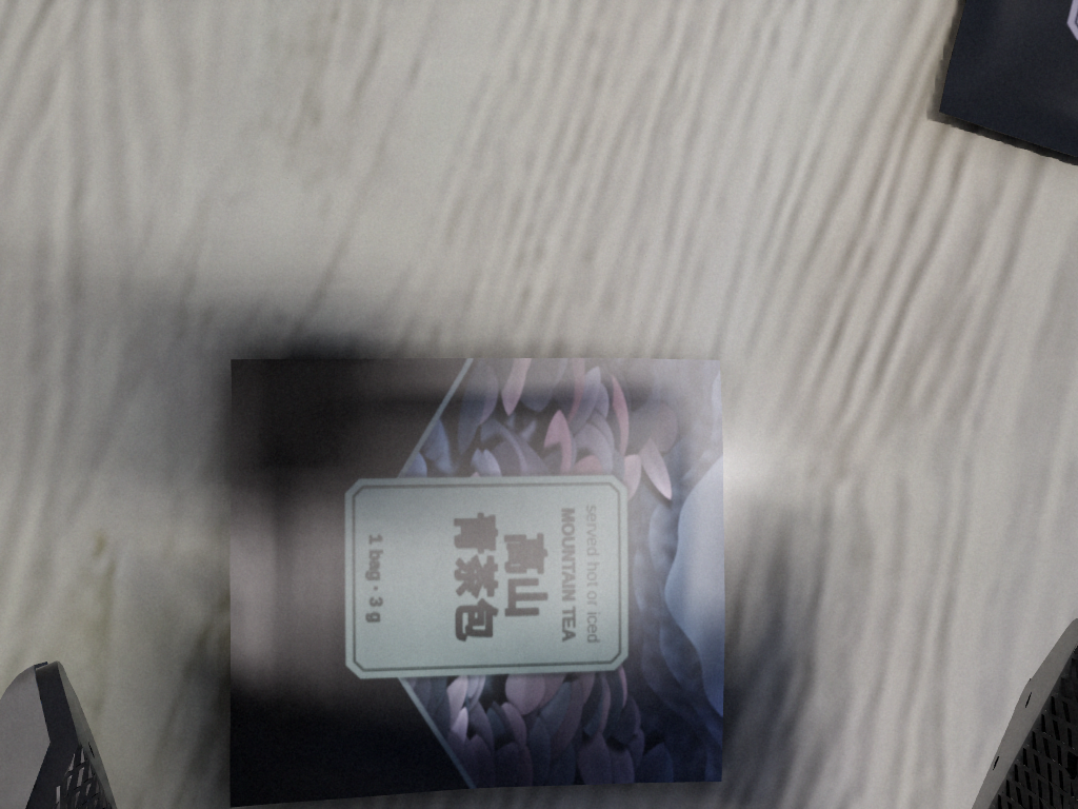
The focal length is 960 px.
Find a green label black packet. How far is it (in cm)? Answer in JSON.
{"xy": [523, 550], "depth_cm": 17.5}
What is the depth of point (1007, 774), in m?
0.106
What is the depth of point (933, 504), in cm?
18.6
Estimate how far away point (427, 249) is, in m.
0.180
